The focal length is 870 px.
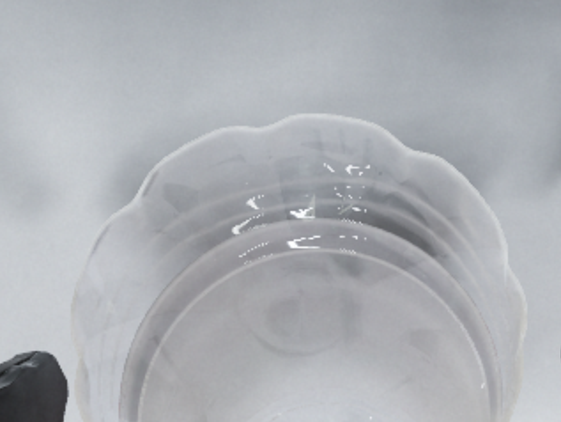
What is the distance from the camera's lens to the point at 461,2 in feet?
0.38

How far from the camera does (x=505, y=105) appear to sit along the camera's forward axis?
13.3cm

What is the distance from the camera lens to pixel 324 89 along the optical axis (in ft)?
0.43

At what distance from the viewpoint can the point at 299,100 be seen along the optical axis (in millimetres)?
133

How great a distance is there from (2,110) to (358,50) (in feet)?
0.18

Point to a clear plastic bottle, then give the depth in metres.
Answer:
(324, 357), 0.113 metres

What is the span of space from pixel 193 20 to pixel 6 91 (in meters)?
0.03

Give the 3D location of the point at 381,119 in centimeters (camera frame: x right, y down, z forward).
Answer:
(1.6, -1.4, 13.7)

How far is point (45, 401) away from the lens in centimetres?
14.2

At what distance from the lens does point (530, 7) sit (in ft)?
0.38

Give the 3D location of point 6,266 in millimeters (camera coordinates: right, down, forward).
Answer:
(-53, 11, 178)

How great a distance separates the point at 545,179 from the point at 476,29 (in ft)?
0.14

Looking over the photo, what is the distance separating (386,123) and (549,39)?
0.03m

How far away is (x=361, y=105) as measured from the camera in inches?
5.27

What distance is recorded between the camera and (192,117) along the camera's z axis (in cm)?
13.7
